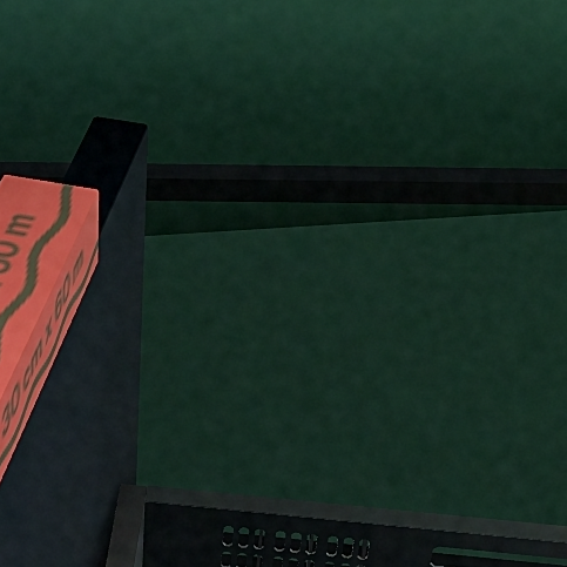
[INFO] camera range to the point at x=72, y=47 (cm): 245
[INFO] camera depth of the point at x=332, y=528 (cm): 132
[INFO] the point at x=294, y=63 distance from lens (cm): 246
